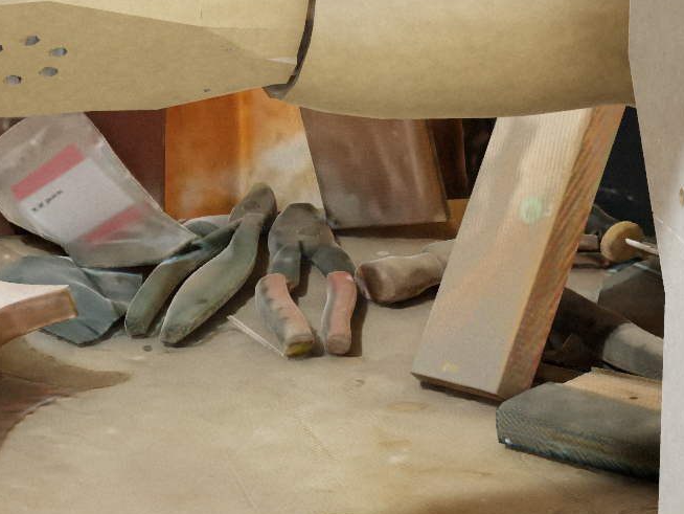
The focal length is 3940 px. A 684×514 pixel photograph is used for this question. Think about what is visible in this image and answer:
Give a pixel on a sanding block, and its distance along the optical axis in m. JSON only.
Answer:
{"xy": [539, 419], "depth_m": 1.938}

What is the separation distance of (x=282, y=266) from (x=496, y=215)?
190 mm

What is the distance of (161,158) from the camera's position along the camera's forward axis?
2244 millimetres

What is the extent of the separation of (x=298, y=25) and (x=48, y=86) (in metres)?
0.105

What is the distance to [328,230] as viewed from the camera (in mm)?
2239

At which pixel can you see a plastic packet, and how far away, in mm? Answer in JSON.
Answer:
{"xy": [108, 226], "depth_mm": 2202}

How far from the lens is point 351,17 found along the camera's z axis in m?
1.598

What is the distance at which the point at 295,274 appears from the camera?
218.1cm

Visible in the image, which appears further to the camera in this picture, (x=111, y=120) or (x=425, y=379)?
(x=111, y=120)

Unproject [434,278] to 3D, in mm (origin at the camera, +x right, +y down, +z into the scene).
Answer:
(51, 12, 2171)

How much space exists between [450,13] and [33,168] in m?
0.647

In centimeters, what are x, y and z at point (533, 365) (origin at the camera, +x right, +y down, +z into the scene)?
(9.8, 5.6, 201.5)

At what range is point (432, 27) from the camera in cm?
160.8

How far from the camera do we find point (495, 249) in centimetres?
203.3

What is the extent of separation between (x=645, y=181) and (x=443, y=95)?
2.052ft

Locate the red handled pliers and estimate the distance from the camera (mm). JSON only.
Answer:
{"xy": [299, 243], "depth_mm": 2217}

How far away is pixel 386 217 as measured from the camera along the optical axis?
7.363ft

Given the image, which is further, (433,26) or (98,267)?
(98,267)

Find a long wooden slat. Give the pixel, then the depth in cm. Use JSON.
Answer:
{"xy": [519, 202], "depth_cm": 203.4}

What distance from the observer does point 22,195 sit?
2.211 metres

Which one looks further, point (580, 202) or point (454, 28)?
point (580, 202)
